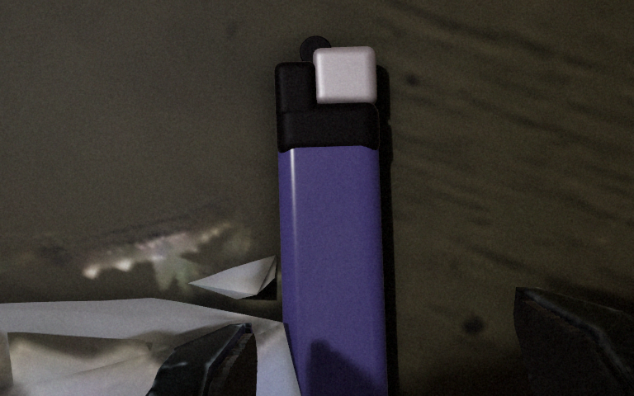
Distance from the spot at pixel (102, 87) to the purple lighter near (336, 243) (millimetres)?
65
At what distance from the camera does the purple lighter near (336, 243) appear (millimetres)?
134
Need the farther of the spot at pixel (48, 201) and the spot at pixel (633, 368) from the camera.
spot at pixel (48, 201)
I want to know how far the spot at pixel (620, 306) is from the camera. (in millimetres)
145
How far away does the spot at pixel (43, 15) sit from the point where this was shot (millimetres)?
148
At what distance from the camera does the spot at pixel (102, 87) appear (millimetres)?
147
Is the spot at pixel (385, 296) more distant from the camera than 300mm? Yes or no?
No.
